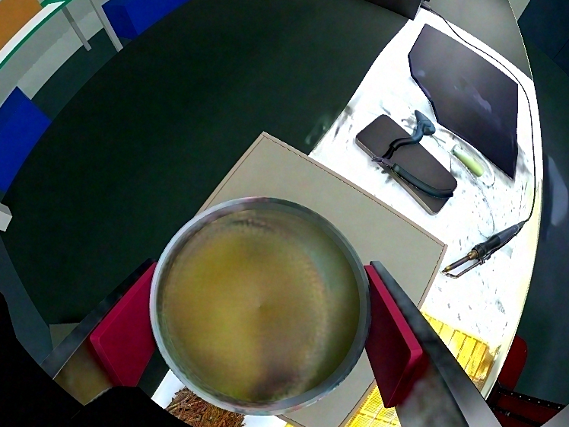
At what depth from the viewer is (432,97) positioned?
0.385 metres

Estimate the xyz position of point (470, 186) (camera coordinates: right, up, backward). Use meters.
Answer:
(0.297, 0.044, -0.337)

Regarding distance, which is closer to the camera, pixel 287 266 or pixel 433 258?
pixel 287 266

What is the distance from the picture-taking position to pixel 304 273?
0.086 metres

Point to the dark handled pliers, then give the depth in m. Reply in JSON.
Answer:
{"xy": [412, 179], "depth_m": 0.318}

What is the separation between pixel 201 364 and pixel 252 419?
0.853ft

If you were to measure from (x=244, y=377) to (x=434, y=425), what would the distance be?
0.203ft

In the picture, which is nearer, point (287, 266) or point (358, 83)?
point (287, 266)

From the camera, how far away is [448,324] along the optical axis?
0.900ft

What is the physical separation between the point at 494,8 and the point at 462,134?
105.0 centimetres

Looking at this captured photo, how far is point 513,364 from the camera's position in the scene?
55.7 cm

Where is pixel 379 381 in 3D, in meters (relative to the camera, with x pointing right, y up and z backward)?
(0.026, -0.046, -0.057)

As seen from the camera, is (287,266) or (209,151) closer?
(287,266)

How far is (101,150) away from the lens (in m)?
0.362

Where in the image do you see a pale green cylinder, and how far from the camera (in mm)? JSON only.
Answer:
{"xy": [478, 167], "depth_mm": 325}

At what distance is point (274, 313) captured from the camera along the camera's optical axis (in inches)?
3.27

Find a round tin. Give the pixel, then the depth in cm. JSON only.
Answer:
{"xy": [288, 277], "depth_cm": 8.6}

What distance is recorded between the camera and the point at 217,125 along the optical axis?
369 mm

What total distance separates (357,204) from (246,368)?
0.338 feet

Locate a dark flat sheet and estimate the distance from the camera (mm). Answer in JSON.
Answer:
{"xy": [478, 108], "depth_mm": 384}

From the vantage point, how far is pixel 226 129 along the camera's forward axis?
0.366 metres
